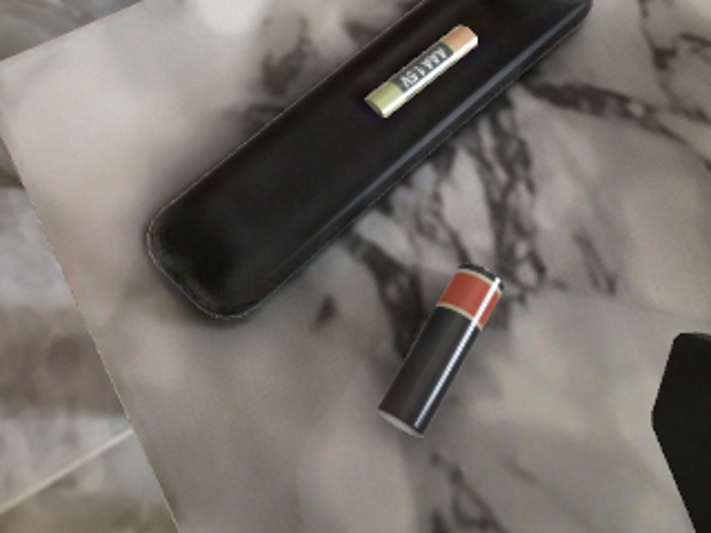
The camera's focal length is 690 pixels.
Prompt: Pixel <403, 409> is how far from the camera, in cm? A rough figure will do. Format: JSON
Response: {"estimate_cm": 18}

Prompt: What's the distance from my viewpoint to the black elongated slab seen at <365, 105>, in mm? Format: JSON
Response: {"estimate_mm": 210}

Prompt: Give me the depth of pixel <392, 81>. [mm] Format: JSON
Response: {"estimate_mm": 211}

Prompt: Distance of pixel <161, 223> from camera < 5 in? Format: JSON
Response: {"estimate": false}

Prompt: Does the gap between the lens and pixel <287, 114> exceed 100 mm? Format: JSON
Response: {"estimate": true}

